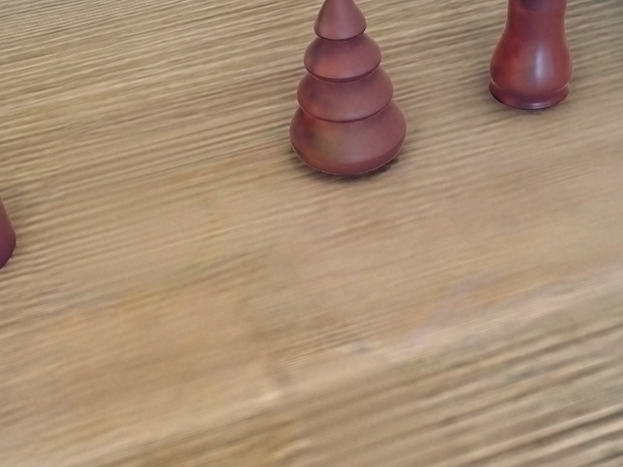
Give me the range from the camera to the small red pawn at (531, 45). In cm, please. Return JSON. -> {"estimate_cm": 26.7}
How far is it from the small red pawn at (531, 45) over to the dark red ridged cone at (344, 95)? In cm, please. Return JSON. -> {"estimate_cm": 6.1}
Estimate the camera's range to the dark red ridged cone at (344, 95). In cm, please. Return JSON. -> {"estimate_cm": 25.0}
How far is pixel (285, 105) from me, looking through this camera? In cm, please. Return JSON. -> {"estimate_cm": 29.3}
